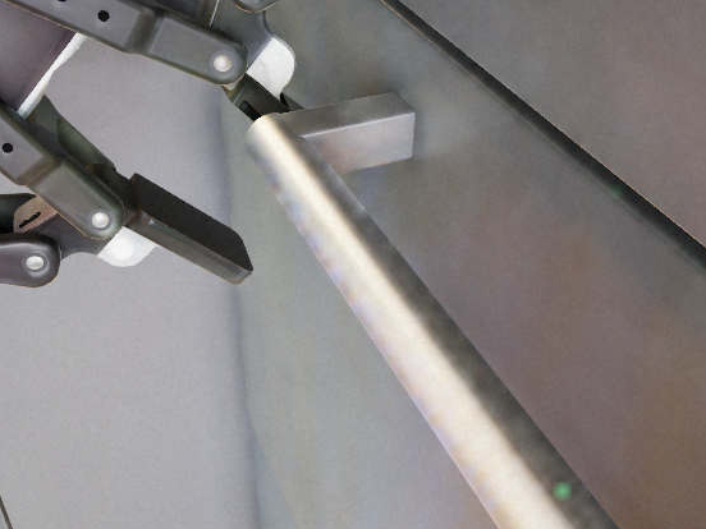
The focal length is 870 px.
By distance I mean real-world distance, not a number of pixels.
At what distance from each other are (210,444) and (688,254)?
1.369 feet

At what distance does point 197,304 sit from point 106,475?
12.3cm

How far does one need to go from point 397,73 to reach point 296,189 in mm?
45

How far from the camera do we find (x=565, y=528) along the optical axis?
0.108 m

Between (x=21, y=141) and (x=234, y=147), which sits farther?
(x=234, y=147)

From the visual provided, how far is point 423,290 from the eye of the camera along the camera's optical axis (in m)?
0.145

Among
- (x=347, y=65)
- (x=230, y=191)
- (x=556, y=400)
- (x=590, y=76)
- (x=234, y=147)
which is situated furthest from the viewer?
(x=230, y=191)

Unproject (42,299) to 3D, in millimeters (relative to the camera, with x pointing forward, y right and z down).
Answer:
(403, -143, 16)

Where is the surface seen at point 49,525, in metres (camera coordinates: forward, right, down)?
(0.492, -0.172, 0.148)

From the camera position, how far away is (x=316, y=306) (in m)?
0.307

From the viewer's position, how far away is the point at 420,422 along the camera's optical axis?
239mm

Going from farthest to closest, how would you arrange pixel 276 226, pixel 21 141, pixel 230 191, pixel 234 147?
1. pixel 230 191
2. pixel 234 147
3. pixel 276 226
4. pixel 21 141

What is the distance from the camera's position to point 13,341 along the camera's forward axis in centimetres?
41.0

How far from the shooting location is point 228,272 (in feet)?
0.776

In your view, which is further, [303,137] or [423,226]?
[423,226]

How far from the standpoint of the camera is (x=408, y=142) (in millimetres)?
196

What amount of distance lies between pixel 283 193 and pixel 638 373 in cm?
7.5

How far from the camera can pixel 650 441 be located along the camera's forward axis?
142mm

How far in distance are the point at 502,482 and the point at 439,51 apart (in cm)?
9.5

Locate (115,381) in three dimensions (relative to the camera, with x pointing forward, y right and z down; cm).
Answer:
(45.0, -12.2, 6.0)

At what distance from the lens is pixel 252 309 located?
0.410 metres

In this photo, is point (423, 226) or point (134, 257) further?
point (134, 257)

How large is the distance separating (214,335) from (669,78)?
0.370 meters
